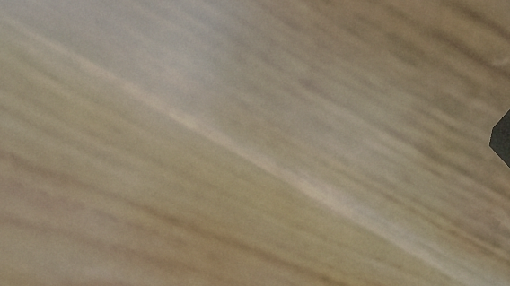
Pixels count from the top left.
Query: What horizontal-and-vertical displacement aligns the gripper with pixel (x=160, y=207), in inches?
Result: left 0.4, then down 3.4
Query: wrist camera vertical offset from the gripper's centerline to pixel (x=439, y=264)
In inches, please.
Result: down 4.3
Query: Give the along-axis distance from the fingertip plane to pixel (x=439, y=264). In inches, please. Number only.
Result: 4.2
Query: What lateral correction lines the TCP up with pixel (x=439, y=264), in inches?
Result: right 3.4
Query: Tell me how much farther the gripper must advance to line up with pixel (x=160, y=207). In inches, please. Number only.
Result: 4.2
